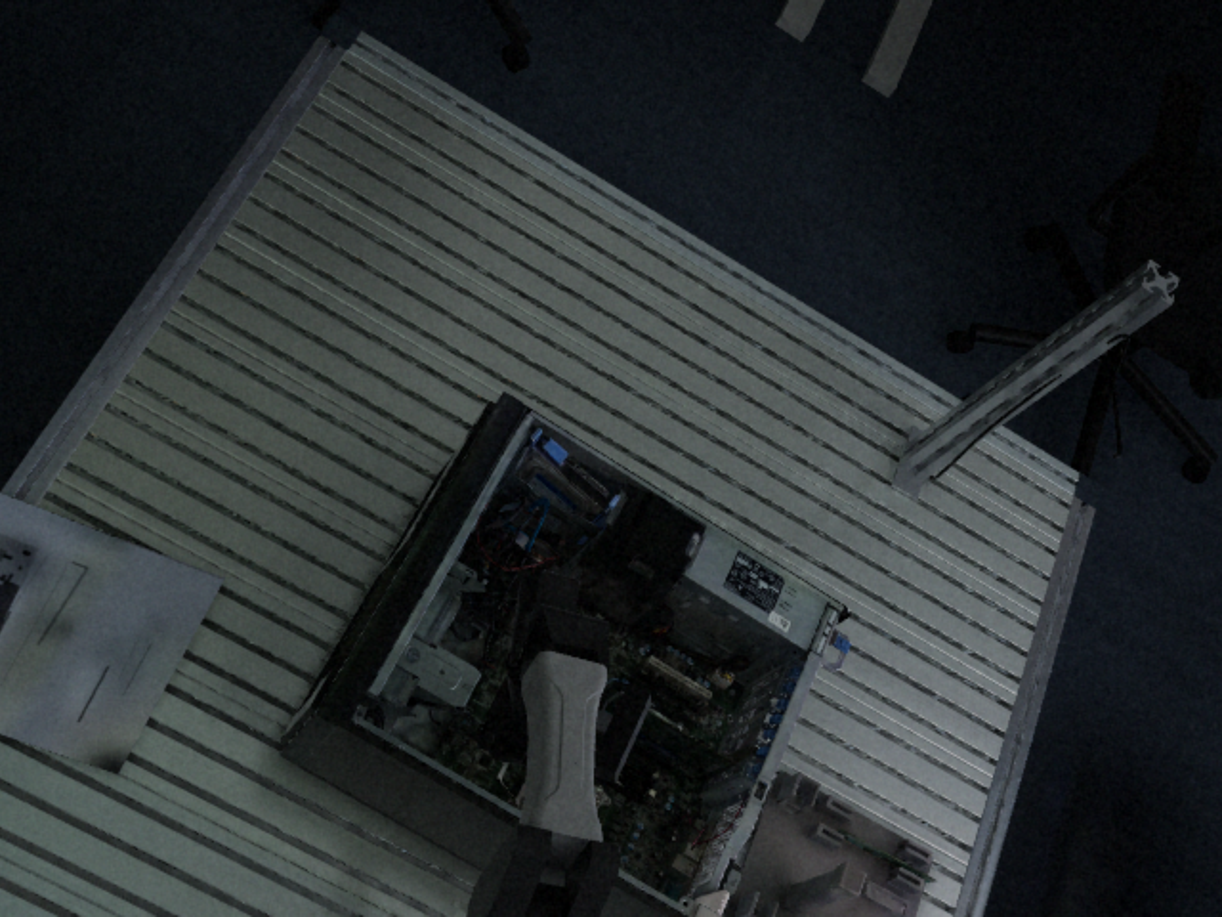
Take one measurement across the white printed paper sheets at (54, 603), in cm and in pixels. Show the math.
True size ≈ 22.9 cm
Opposite edges: (3, 735), (85, 525)
Size in the image = √((85 − 3)² + (735 − 525)²) = 225 px
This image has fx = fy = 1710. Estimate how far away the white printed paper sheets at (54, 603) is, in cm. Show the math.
Distance = focal length × true size ÷ size in the image = 1710 × 22.9 ÷ 225 = 174.0 cm
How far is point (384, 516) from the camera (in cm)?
192.0
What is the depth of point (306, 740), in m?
1.692
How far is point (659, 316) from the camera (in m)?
2.191
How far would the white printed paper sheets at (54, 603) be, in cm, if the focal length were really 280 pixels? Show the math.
Distance = focal length × true size ÷ size in the image = 280 × 22.9 ÷ 225 = 28.5 cm
